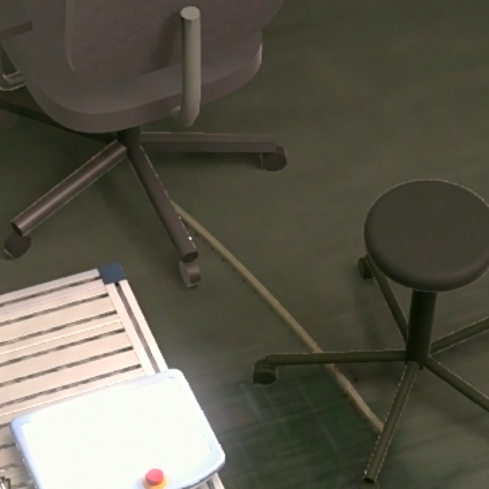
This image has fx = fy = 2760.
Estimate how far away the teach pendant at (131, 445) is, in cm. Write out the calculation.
Actual span ≈ 29.5 cm
Endpoints: (31, 477), (207, 422)
Span in pixels = √((207 - 31)² + (477 - 422)²) = 184 px
Depth = focal length · actual span / span in pixels = 2760 · 29.5 / 184 = 442.5 cm
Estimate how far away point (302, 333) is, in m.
5.610
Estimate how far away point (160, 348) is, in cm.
559.3
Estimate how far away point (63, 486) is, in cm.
430.0
